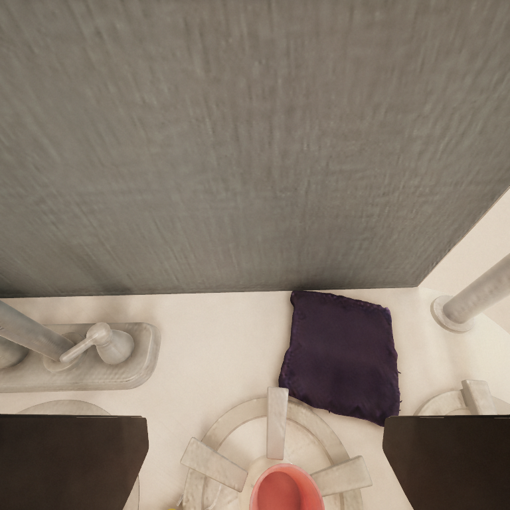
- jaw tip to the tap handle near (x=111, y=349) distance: 19.5 cm
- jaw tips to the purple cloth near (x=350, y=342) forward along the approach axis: 17.2 cm
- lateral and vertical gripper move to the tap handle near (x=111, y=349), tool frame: Left by 12.4 cm, then down by 5.5 cm
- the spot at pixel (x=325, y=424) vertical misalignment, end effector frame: Down by 11.2 cm
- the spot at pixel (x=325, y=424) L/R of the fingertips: Right
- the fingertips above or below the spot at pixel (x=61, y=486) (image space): Above
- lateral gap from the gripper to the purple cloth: Right by 8.9 cm
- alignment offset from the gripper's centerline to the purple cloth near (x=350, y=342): Right by 8.9 cm, then down by 6.6 cm
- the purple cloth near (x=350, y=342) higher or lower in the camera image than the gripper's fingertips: Higher
